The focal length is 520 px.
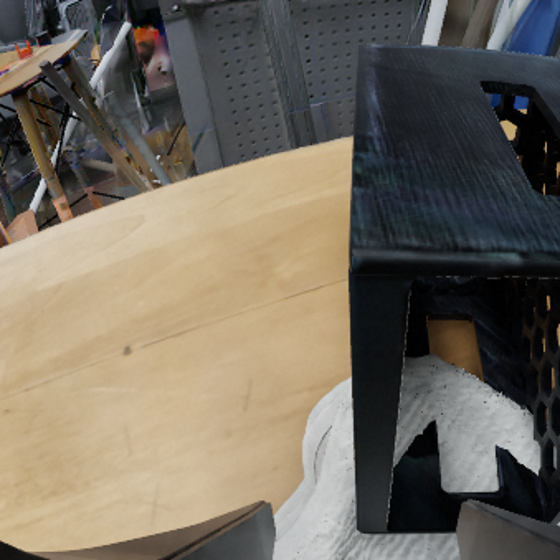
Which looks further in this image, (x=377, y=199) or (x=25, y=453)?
(x=25, y=453)

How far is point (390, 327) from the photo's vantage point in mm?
99

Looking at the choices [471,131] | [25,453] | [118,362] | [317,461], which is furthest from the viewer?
[118,362]

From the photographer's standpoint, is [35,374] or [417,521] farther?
[35,374]

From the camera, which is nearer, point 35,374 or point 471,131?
point 471,131

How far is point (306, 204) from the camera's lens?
1.133 feet

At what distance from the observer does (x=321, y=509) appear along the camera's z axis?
0.572ft

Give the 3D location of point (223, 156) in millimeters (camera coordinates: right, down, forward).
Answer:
(-115, -248, 1025)

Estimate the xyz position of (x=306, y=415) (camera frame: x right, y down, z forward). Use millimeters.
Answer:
(12, 61, 231)

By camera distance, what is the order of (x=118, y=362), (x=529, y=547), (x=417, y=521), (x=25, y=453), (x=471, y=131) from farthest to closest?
(x=118, y=362), (x=25, y=453), (x=417, y=521), (x=471, y=131), (x=529, y=547)

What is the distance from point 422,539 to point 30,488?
0.185 meters

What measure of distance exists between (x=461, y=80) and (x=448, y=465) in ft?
0.475

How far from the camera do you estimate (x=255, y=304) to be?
285 mm

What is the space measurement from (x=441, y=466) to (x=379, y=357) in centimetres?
11.2

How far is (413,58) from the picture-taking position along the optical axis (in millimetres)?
168

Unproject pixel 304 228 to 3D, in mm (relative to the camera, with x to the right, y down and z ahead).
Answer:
(15, -32, 327)

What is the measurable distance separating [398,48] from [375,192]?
104mm

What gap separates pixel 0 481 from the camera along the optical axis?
8.91 inches

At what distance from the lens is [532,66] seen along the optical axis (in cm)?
16.2

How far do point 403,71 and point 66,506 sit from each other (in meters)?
0.226

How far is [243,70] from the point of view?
91.2cm

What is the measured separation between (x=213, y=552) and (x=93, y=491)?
177 millimetres

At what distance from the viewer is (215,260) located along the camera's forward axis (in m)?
0.316
